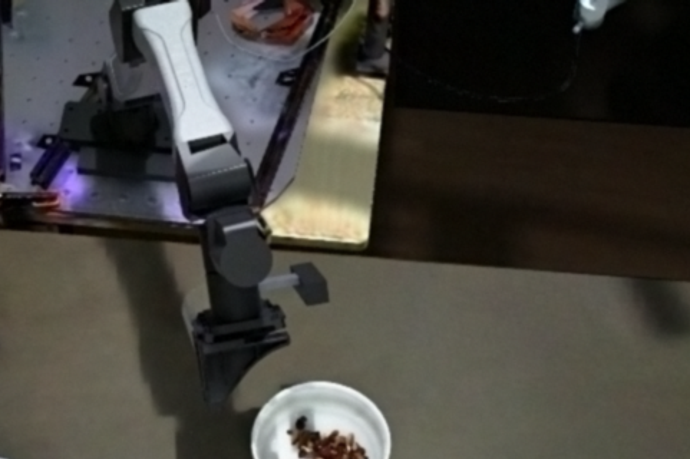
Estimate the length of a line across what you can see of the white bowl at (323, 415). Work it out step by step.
Actual size: about 16.2 cm
Opposite edges: (251, 446), (390, 446)
Apparent size = 390 - 251 = 139 px
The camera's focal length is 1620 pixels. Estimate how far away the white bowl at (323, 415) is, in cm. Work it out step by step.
Distance = focal length * actual size / apparent size = 1620 * 16.2 / 139 = 188.8 cm
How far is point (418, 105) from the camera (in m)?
3.462
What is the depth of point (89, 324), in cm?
205.3
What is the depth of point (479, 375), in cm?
202.5
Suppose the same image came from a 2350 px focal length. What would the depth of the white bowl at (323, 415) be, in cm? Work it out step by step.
Distance = focal length * actual size / apparent size = 2350 * 16.2 / 139 = 273.9 cm
